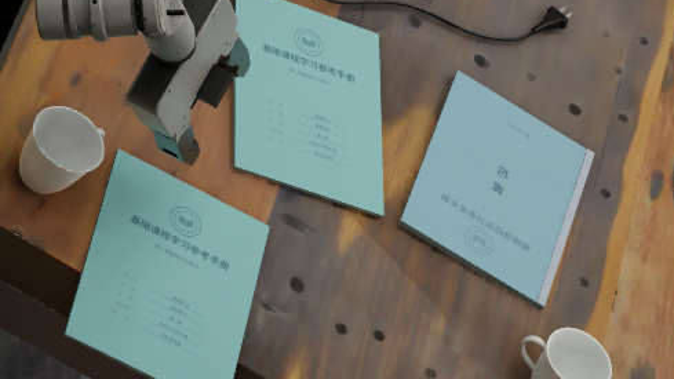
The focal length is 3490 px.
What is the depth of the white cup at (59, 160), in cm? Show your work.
Actual span ≈ 10.1 cm
Edges: (45, 194), (79, 113)
Span in pixels = √((79 − 45)² + (194 − 113)²) = 88 px
Depth = focal length × actual span / span in pixels = 3490 × 10.1 / 88 = 400.6 cm
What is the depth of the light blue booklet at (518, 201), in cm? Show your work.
Actual span ≈ 21.3 cm
Edges: (427, 146), (569, 232)
Span in pixels = √((569 − 427)² + (232 − 146)²) = 166 px
Depth = focal length × actual span / span in pixels = 3490 × 21.3 / 166 = 447.8 cm
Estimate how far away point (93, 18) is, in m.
3.58
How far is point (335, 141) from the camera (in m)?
4.32
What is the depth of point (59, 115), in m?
4.00
